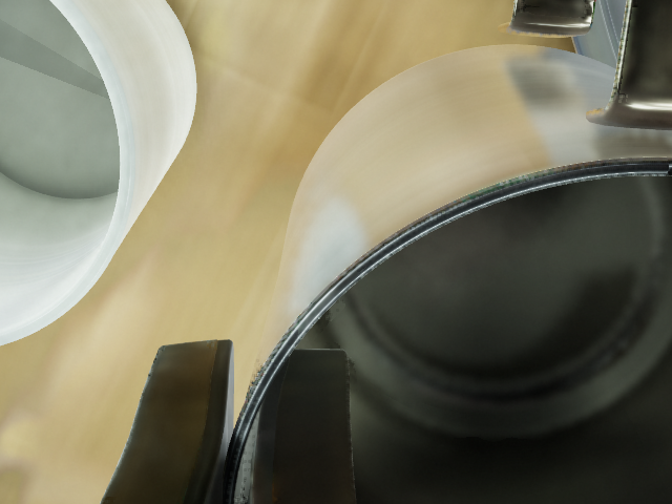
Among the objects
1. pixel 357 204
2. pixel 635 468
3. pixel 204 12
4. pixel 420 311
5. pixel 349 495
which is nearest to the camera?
pixel 349 495

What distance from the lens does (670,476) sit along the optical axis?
0.132 m

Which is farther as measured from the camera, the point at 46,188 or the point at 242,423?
the point at 46,188

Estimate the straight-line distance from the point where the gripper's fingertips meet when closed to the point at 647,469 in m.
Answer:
0.068

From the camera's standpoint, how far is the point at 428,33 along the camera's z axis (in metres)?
0.225

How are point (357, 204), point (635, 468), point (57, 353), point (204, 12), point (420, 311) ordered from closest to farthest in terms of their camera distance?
point (357, 204) < point (635, 468) < point (420, 311) < point (204, 12) < point (57, 353)

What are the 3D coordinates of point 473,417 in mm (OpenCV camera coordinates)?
(23, 28, 162)

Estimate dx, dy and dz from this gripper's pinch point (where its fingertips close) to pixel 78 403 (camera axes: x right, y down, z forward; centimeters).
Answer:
(-6.3, 2.3, 16.2)

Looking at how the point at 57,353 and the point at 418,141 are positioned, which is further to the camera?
the point at 57,353

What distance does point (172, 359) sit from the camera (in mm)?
89

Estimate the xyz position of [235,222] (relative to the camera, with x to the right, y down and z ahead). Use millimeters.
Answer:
(-26, -8, 241)

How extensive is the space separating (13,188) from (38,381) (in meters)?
0.057

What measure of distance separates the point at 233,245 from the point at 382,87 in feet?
0.374

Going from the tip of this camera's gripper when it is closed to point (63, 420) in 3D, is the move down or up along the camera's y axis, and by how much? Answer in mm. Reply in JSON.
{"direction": "down", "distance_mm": 28}

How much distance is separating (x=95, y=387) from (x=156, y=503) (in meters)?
0.200

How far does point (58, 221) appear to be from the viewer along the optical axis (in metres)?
0.222

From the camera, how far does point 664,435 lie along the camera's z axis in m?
0.141

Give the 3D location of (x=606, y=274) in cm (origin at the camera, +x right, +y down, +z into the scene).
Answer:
(4.4, 0.4, 15.6)

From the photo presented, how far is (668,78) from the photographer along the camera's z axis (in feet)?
0.227

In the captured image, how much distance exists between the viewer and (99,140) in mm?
233

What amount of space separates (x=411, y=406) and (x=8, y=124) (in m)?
0.131

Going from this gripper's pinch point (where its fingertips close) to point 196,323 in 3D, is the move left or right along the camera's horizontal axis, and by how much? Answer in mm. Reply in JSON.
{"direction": "left", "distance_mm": 29}

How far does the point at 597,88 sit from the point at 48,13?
0.160 meters

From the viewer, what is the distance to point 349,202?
0.092 meters

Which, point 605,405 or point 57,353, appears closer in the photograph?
point 605,405

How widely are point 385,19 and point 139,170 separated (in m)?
0.091

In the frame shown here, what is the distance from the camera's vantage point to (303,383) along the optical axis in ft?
0.278
